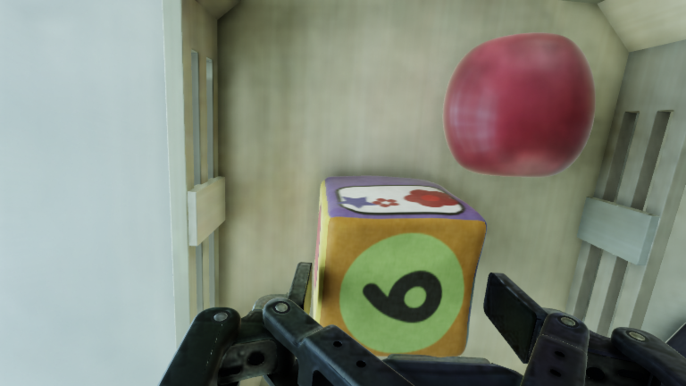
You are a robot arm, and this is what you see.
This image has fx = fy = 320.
Is the point at (472, 65) in front of the point at (27, 164), as seen from the camera? (Y/N)
Y
Please compare the point at (463, 254) and the point at (434, 168) and say which is nearer to the camera.
The point at (463, 254)
Let me know the depth of the point at (571, 325).
0.108 m
